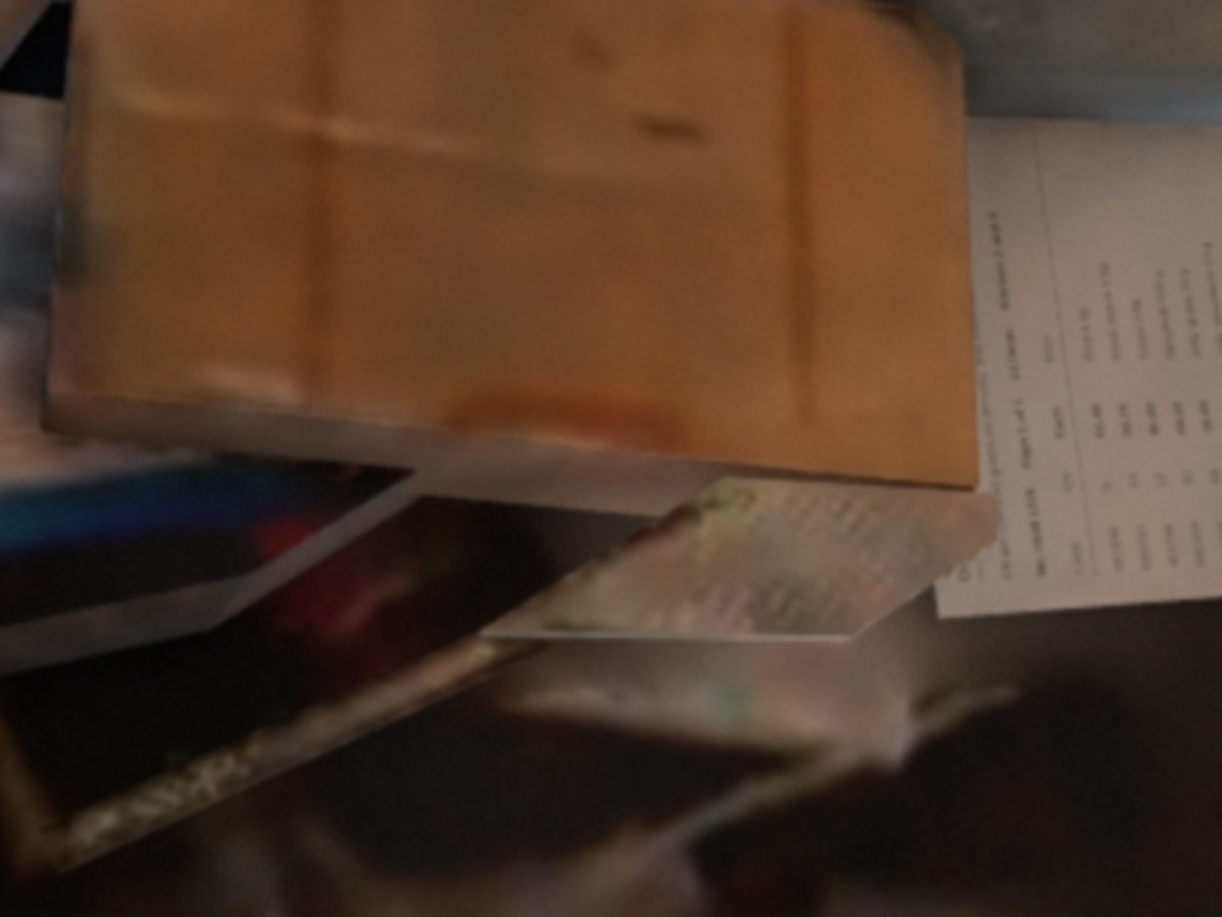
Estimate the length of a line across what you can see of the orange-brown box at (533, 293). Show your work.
Actual span: about 16.1 cm
Endpoints: (57, 218), (975, 363)
Span in pixels = sqrt((975 - 57)^2 + (363 - 218)^2) = 929 px
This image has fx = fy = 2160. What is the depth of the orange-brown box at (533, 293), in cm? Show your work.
Depth = focal length * actual span / span in pixels = 2160 * 16.1 / 929 = 37.4 cm
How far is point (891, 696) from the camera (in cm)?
48.9
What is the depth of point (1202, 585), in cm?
52.6
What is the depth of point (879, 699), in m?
0.488
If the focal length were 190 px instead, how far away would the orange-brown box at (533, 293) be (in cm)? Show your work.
Depth = focal length * actual span / span in pixels = 190 * 16.1 / 929 = 3.3 cm
